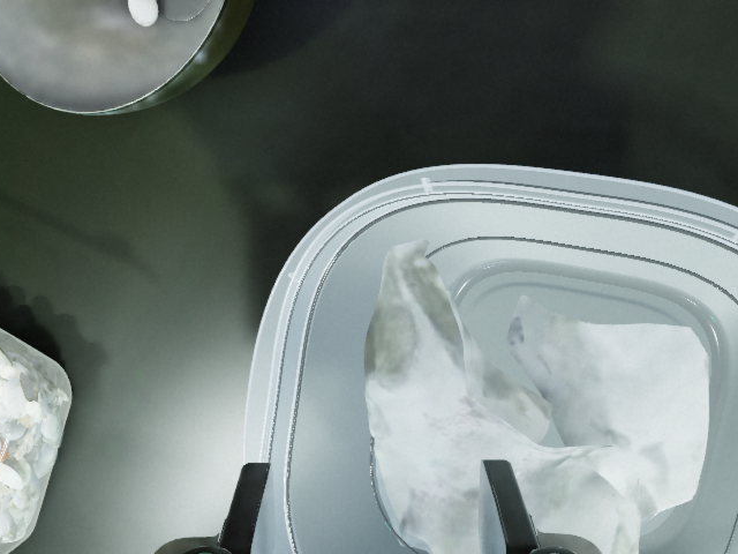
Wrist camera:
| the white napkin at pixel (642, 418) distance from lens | 0.27 m |
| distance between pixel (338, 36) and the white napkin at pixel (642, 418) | 0.18 m |
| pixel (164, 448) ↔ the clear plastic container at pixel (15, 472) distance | 0.06 m |
